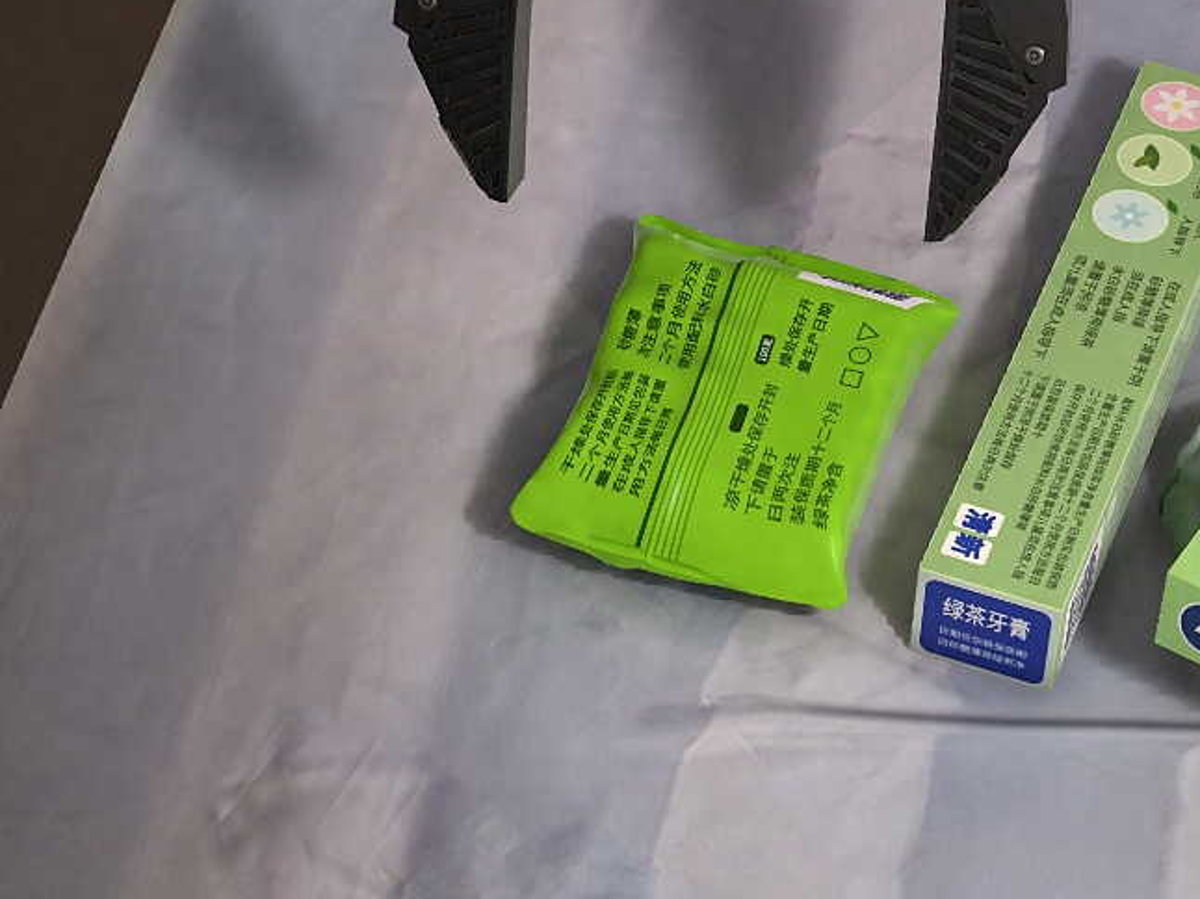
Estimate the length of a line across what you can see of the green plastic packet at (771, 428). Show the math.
Actual size ~ 7.6 cm
Endpoints: (594, 358), (878, 471)
Size in the image = sqrt((878 - 594)**2 + (471 - 358)**2) = 306 px
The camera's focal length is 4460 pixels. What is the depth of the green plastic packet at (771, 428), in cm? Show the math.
Distance = focal length * actual size / size in the image = 4460 * 7.6 / 306 = 110.8 cm
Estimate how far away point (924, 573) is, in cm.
106.3
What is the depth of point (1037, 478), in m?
1.084
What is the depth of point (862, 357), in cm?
111.6
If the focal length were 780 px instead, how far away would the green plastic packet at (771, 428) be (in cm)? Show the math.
Distance = focal length * actual size / size in the image = 780 * 7.6 / 306 = 19.4 cm
